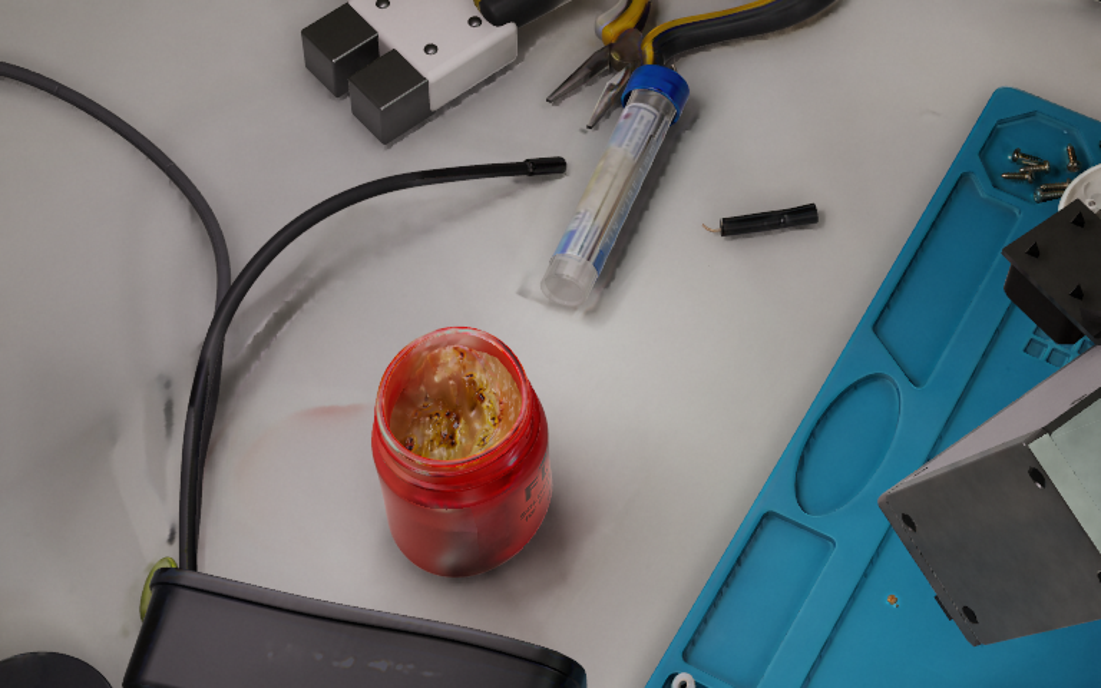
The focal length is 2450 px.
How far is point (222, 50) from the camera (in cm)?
90.0
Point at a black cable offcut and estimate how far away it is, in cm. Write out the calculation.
Position in the image: (744, 225)
Endpoints: (708, 230), (817, 213)
Span in pixels = sqrt((817 - 708)^2 + (230 - 213)^2) = 110 px
True span: about 3.8 cm
Distance from the camera = focal length * true span / span in pixels = 2450 * 3.8 / 110 = 84.6 cm
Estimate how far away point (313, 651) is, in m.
0.708
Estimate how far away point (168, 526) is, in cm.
79.4
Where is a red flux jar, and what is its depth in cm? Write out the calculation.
Position in the image: (483, 424)
Endpoints: (434, 329), (490, 570)
Span in pixels = sqrt((490 - 434)^2 + (570 - 329)^2) = 247 px
True span: about 8.1 cm
Distance from the camera = focal length * true span / span in pixels = 2450 * 8.1 / 247 = 80.3 cm
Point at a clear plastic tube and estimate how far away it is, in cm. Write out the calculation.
Position in the image: (628, 144)
Endpoints: (585, 187), (630, 208)
Span in pixels = sqrt((630 - 585)^2 + (208 - 187)^2) = 50 px
True span: about 1.7 cm
Distance from the camera = focal length * true span / span in pixels = 2450 * 1.7 / 50 = 83.3 cm
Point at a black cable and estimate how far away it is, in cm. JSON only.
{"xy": [48, 83], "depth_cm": 88.7}
